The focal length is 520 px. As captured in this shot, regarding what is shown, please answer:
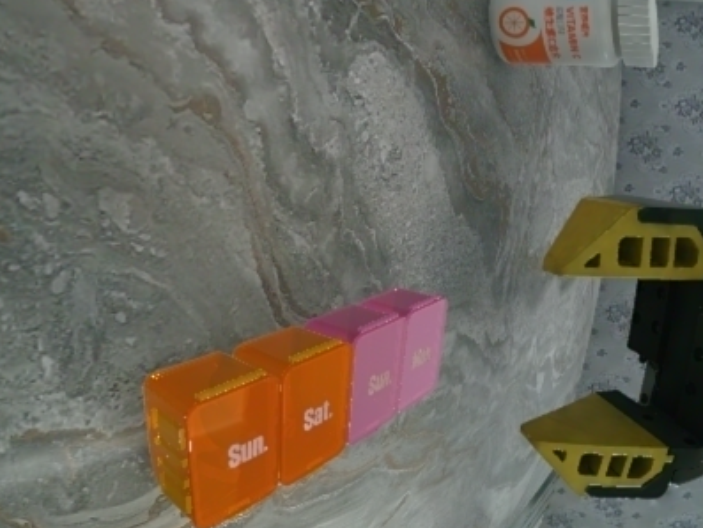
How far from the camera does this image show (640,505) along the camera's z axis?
0.637 meters

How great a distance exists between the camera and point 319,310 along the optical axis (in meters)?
0.169

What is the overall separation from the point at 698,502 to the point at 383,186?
0.737 metres

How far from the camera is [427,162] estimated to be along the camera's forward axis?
0.207 metres

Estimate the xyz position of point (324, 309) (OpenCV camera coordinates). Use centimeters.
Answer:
(-0.9, 1.5, 17.1)

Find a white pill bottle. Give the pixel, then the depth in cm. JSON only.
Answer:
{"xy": [526, 15], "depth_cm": 21.7}

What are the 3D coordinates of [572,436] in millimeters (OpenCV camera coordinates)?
(90, 68, 187)

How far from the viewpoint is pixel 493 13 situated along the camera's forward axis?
0.227 m

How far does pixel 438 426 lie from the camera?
270 millimetres

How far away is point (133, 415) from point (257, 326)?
4.5 cm

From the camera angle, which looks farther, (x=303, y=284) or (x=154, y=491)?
(x=303, y=284)

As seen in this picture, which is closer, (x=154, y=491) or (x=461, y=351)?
(x=154, y=491)

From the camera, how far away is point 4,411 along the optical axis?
0.297 ft

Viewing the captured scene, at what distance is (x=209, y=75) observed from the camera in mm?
118

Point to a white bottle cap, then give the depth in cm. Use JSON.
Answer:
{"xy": [629, 0], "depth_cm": 18.7}

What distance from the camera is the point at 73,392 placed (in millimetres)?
104

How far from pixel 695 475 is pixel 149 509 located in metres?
0.212

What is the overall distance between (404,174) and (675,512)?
73.5 cm

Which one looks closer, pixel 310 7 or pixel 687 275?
pixel 310 7
